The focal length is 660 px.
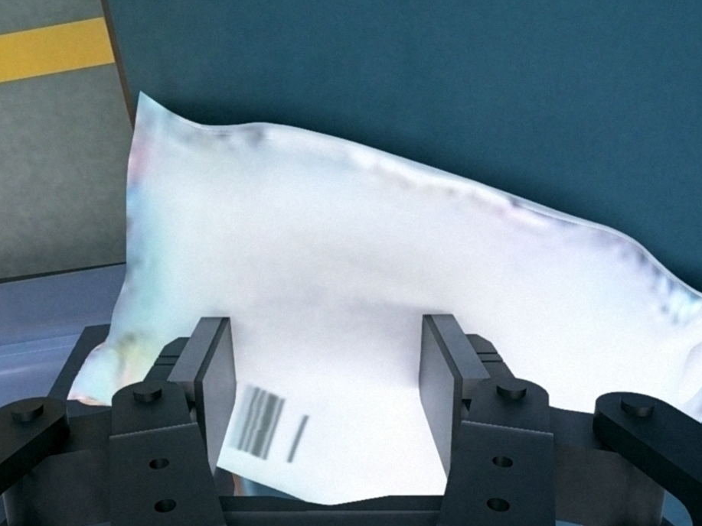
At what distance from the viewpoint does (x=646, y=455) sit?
98 mm

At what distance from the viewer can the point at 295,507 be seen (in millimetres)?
85

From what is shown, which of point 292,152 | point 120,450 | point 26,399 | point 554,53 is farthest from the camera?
point 554,53

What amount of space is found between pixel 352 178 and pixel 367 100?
0.029 meters

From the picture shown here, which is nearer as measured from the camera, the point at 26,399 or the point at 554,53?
the point at 26,399

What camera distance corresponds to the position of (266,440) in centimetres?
16.8

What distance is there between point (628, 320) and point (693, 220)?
4.1 centimetres

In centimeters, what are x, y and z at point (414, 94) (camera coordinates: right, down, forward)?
(1.5, -4.0, 15.9)

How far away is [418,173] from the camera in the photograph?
0.140 meters

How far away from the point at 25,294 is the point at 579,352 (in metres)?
0.769

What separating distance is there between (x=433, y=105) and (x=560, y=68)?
0.030 metres

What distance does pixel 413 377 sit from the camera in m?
0.160

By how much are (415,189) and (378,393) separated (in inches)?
2.06

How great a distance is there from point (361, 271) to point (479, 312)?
29 millimetres

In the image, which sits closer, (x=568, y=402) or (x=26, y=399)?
(x=26, y=399)

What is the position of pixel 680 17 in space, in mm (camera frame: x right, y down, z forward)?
(74, -55, 157)

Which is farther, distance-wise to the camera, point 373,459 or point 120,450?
point 373,459

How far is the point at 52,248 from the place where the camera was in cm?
95.1

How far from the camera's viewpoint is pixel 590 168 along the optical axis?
0.558ft

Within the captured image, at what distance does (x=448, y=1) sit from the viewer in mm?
151

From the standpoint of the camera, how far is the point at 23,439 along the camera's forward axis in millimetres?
96

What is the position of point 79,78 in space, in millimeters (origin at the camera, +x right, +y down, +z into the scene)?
(-356, -243, 855)

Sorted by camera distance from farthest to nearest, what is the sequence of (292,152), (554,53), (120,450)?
(554,53), (292,152), (120,450)
